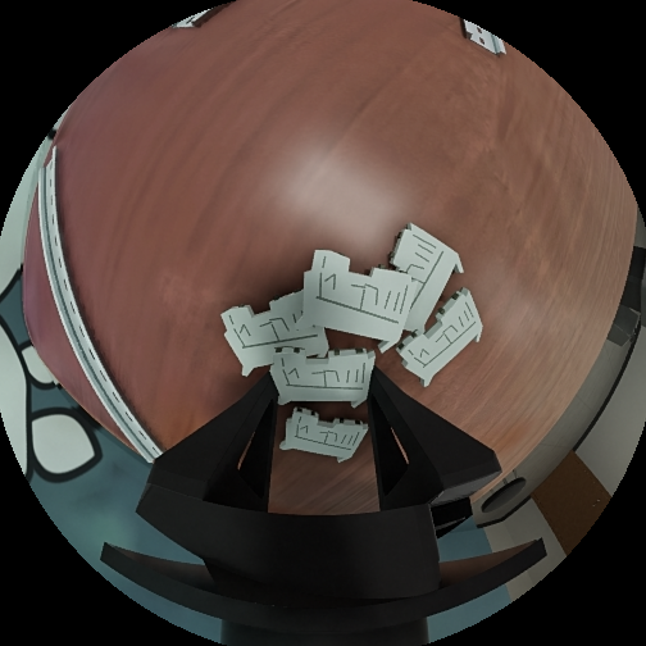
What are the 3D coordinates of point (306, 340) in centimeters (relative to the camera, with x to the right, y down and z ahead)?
(-0.7, 0.8, 10.6)

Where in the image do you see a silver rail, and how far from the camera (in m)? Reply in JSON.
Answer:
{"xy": [76, 337], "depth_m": 0.108}

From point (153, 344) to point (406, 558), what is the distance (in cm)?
15.1

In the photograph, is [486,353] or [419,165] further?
[486,353]

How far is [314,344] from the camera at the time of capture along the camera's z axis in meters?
0.107

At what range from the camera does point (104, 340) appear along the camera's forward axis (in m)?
0.112

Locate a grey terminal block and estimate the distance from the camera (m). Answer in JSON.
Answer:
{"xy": [347, 368], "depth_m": 0.102}

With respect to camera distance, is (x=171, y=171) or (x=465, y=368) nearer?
(x=171, y=171)

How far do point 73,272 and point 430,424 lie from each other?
0.743ft

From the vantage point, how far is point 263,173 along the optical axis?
0.288ft

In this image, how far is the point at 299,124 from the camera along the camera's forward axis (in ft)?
0.262

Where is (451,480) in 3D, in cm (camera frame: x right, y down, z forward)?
(2.8, 3.4, 3.7)

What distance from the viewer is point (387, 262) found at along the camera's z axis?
10.2 cm

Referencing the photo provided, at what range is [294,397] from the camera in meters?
0.112

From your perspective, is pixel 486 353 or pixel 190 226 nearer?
pixel 190 226

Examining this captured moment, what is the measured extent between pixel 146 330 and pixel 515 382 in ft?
0.839

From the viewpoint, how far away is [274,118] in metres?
0.078

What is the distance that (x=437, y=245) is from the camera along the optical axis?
9.3 centimetres

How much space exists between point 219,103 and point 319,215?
8.7 centimetres
